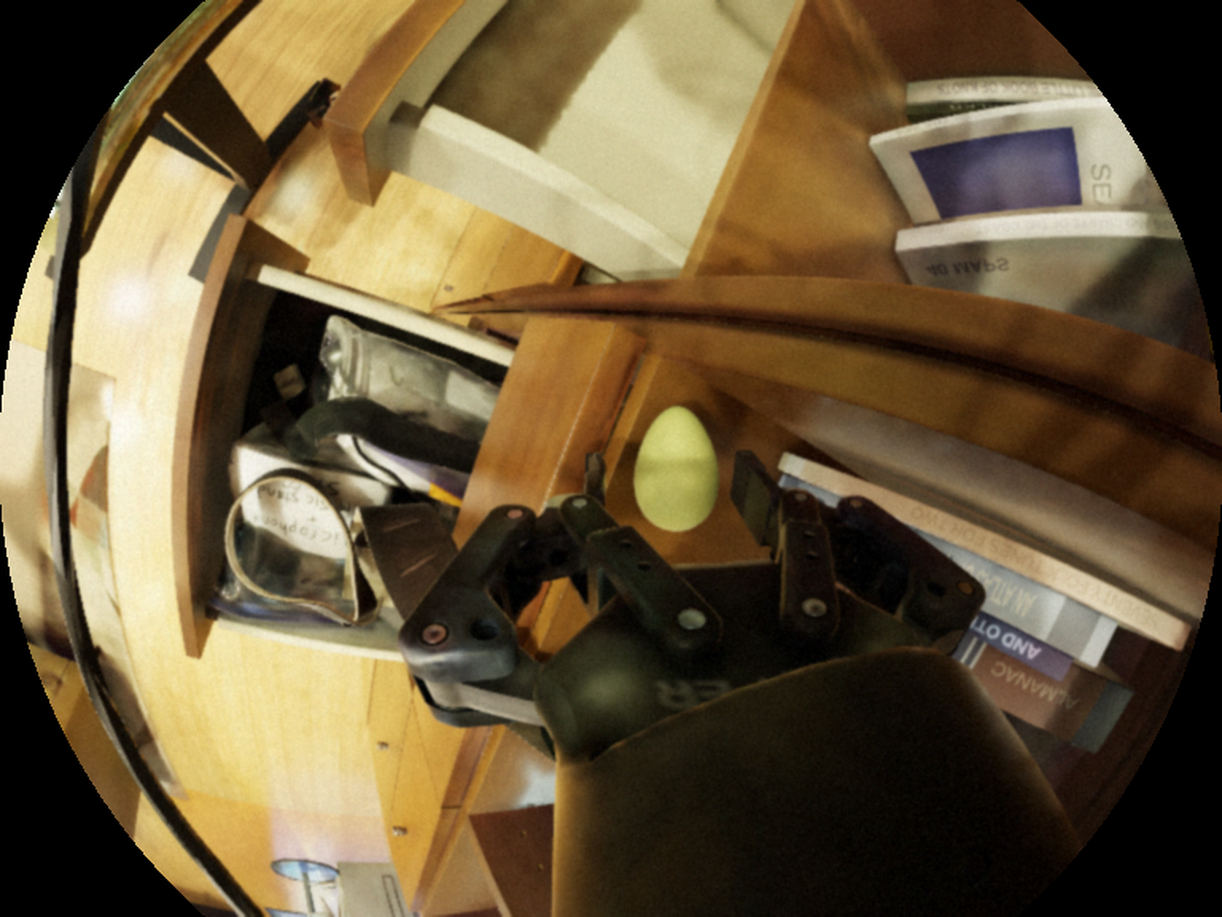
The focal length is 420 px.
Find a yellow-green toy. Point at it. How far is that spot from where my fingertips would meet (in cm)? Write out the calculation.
Where the fingertips would meet: pixel (668, 471), depth ≈ 17.2 cm
Yellow-green toy: pixel (662, 489), depth ≈ 16.4 cm
Ahead = object depth - fingertip depth = 16.4 - 17.2 = -0.8 cm
Right of the fingertips ≈ -0.3 cm
Down from the fingertips ≈ 0.7 cm
Total distance = √(ahead² + right² + down²) = √((-0.8)² + (-0.3)² + 0.7²) = 1.1 cm
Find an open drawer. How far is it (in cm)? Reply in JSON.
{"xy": [223, 379], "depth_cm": 21.6}
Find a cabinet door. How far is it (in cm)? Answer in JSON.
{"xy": [451, 288], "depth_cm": 74.1}
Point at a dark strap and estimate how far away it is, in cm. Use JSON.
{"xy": [390, 438], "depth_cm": 25.8}
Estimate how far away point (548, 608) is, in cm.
19.9
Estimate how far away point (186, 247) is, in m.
0.618
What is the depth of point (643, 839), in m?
0.029
